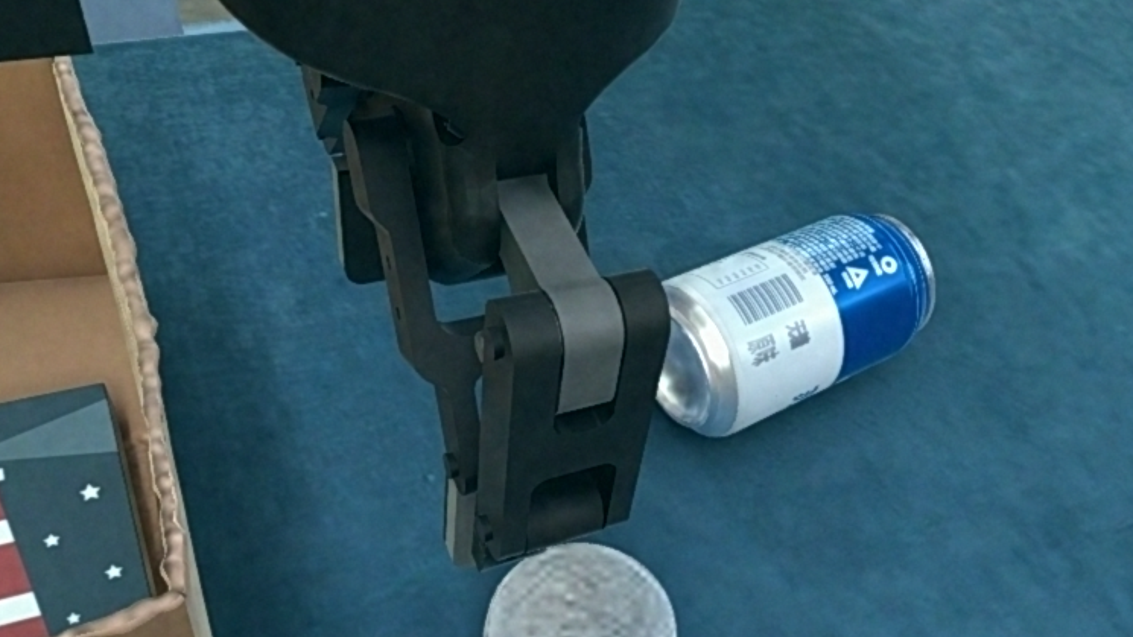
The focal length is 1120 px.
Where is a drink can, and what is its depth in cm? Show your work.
Location: (858, 304)
Edge pixels: (760, 245), (817, 392)
Size in the image = √((817 - 760)² + (392 - 245)²) = 158 px
Actual size ≈ 6.2 cm
Depth = focal length × actual size / size in the image = 1120 × 6.2 / 158 = 43.9 cm
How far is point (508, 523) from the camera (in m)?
0.183
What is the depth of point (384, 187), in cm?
18.1
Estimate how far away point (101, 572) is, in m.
0.345
